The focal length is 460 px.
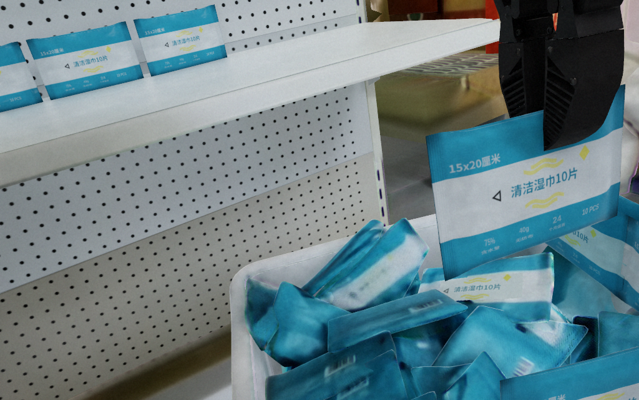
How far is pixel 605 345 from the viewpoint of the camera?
37.8 cm

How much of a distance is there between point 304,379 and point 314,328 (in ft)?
0.241

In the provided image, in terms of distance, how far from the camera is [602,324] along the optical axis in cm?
39.8

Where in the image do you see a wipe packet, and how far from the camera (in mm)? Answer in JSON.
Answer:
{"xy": [380, 319], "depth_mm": 409}

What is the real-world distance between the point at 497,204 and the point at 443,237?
1.42 inches

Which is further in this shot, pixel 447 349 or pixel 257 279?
pixel 257 279

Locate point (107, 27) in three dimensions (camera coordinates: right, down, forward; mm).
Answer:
(-308, -250, 669)

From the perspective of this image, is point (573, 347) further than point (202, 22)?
No

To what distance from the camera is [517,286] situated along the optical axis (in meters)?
0.418

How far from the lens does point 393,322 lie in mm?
392

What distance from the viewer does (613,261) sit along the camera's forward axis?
0.425 m

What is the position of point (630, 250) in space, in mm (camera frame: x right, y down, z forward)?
(273, 44, 403)

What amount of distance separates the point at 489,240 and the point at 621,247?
0.226 metres

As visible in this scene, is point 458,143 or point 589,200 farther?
point 589,200

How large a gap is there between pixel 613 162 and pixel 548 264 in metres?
0.158

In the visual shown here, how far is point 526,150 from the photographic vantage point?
26.0cm

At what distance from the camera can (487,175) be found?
0.844 ft

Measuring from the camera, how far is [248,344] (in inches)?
15.80
